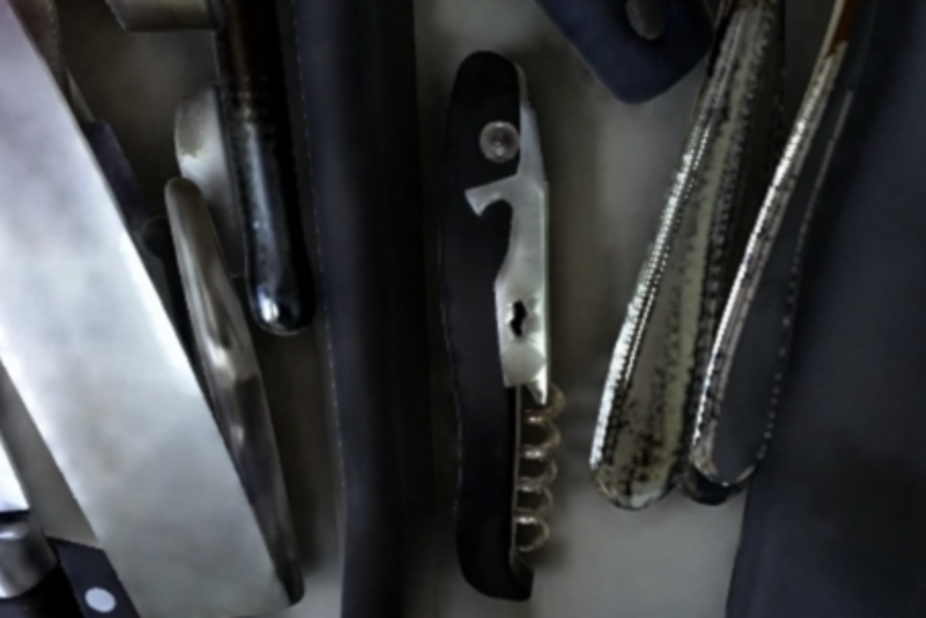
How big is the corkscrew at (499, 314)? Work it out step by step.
True span ≈ 12.8 cm
Edge pixels: (486, 49), (515, 601)
Apparent span = √((515 − 486)² + (601 − 49)²) = 553 px
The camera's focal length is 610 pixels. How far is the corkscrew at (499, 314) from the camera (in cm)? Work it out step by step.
Depth = focal length × true span ÷ apparent span = 610 × 12.8 ÷ 553 = 14.1 cm
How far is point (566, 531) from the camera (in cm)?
16.7
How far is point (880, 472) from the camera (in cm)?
12.2
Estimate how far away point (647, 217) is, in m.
0.14
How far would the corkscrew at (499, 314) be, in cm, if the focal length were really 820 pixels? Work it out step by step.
Depth = focal length × true span ÷ apparent span = 820 × 12.8 ÷ 553 = 19.0 cm
